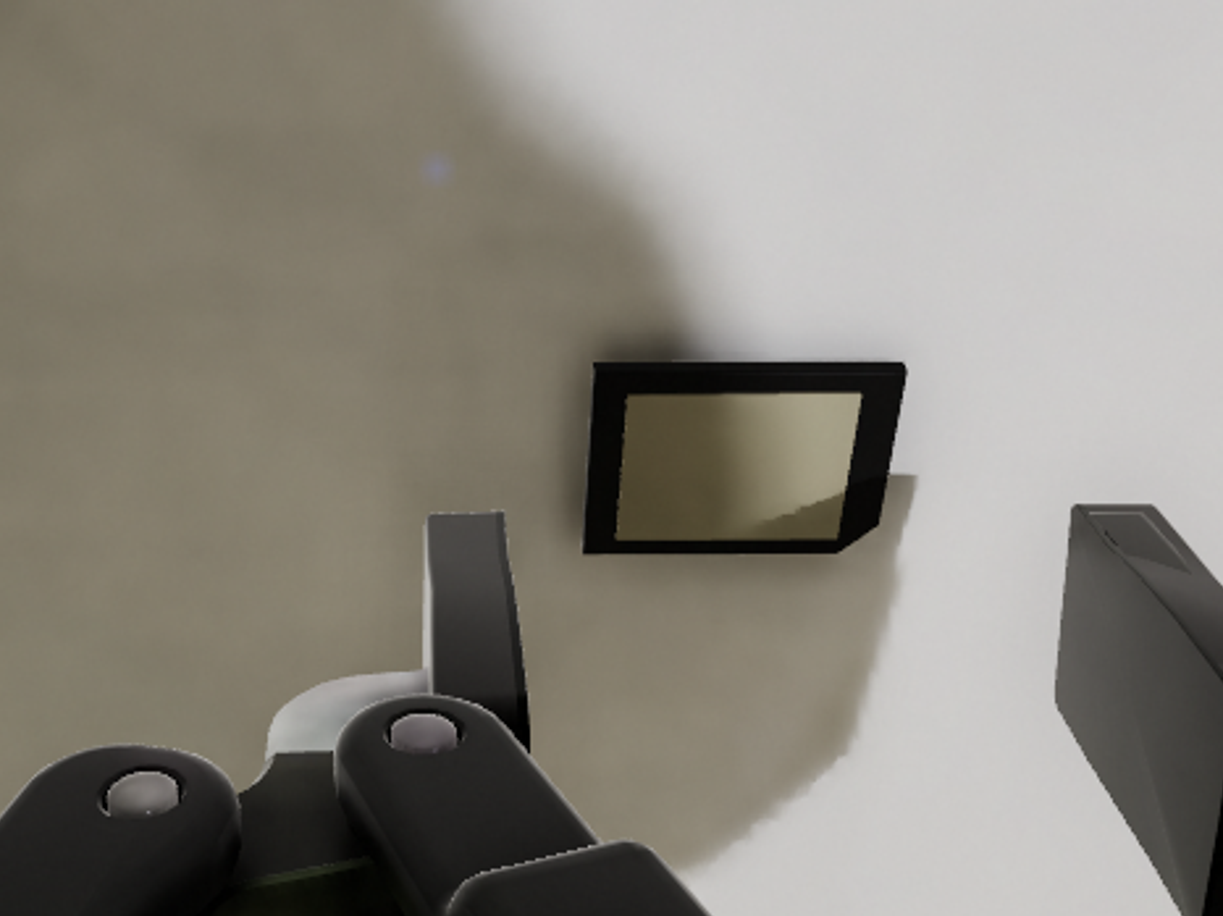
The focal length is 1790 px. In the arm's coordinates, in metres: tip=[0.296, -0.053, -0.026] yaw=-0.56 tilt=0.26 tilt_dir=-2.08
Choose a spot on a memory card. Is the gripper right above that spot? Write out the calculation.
Memory card: pixel (715, 494)
Spot straight below the gripper: (744, 456)
Offset right in the image ≈ -0.003 m
Offset up in the image ≈ -0.004 m
Image right, in the arm's axes = (cos(yaw), sin(yaw)) = (cos(-0.56), sin(-0.56)) = (0.847, -0.531)
Image up, in the arm's axes = (-sin(yaw), cos(yaw)) = (0.531, 0.847)
Move = offset right × image right + offset up × image up = -0.003 × (0.847, -0.531) + (-0.004) × (0.531, 0.847) = (-0.005, -0.002) m
Target = tip + move = (0.296, -0.053) + (-0.005, -0.002) = (0.291, -0.055) m
Length of the move = √((-0.005)² + (-0.002)²) = 0.005 m
Lined up (within 0.02 m)? 0.005 < 0.02, so yes
